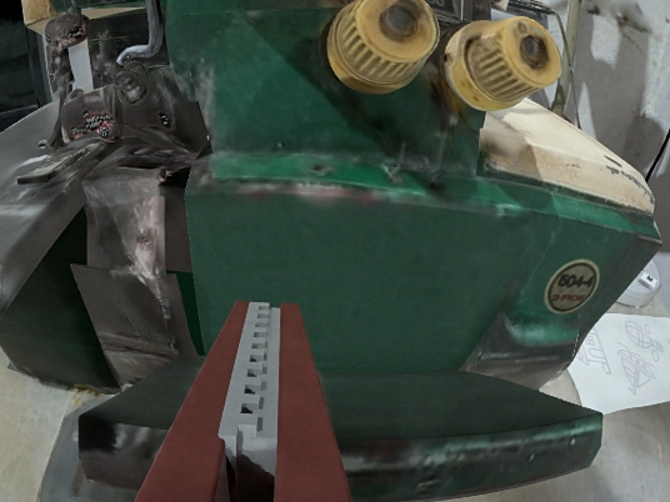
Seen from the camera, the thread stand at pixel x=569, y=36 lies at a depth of 351 millimeters.
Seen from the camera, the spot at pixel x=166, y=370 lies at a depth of 111 millimeters.
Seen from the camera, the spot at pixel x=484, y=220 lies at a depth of 114 millimeters.
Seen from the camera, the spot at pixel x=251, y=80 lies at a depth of 104 millimeters.
